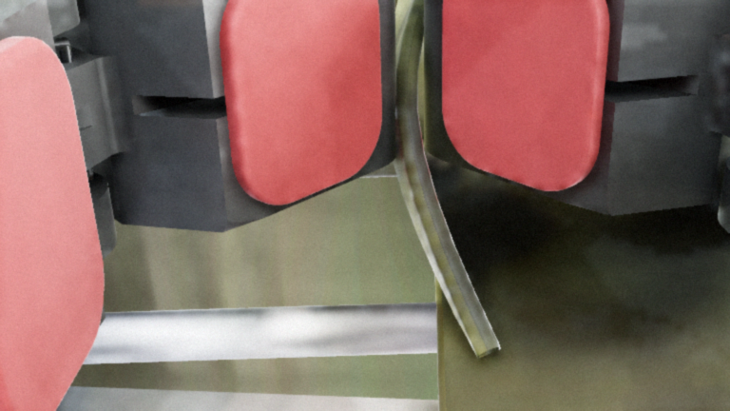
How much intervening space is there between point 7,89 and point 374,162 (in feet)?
0.251

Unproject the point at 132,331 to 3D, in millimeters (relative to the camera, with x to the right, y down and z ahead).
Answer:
(-54, 29, 189)

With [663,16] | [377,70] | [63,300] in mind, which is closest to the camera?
[63,300]

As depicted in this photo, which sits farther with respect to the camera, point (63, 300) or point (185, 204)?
point (185, 204)

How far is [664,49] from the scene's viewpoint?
112mm

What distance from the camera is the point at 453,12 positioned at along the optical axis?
0.129m

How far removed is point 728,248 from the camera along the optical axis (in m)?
0.133

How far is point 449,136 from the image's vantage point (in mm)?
138

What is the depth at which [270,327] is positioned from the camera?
18.9cm

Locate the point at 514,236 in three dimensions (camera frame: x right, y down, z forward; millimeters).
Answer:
(27, 6, 149)

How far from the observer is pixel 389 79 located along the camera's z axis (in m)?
0.138

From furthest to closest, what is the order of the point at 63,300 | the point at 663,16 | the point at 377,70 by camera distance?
the point at 377,70 → the point at 663,16 → the point at 63,300

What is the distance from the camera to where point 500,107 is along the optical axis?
12.7 centimetres

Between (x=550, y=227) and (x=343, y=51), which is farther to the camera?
(x=550, y=227)

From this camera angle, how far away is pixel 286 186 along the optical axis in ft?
0.402

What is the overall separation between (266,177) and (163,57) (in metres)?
0.022

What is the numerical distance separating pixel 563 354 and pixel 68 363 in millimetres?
72

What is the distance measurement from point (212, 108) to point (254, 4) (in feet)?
0.055

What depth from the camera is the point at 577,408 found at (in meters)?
0.114

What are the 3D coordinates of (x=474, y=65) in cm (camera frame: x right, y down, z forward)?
(1.7, -2.2, 12.9)

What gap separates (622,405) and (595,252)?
34mm

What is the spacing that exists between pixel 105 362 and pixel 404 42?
10.5cm
